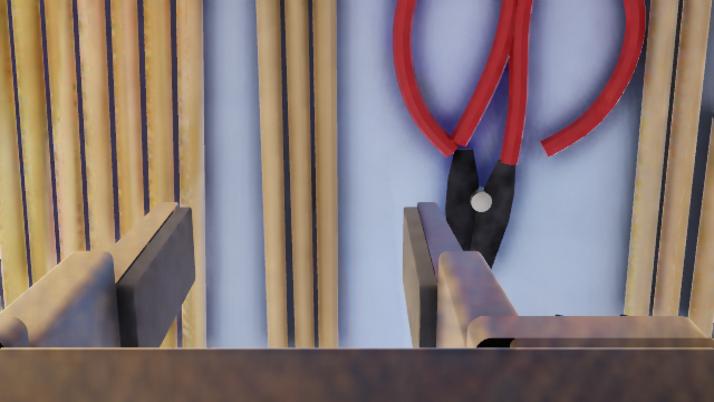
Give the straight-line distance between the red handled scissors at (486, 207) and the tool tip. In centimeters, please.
14.0
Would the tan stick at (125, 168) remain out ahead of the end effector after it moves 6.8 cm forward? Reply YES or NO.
YES
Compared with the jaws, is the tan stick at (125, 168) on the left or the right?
left
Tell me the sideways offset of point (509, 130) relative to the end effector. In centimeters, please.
7.0 right
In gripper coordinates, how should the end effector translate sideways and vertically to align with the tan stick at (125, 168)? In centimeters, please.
7.4 left, then 1.2 down
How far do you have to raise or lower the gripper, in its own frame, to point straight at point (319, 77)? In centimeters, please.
2.2 up
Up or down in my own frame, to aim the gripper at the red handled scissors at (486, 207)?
down
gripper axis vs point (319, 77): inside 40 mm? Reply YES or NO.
YES
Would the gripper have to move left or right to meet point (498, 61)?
right
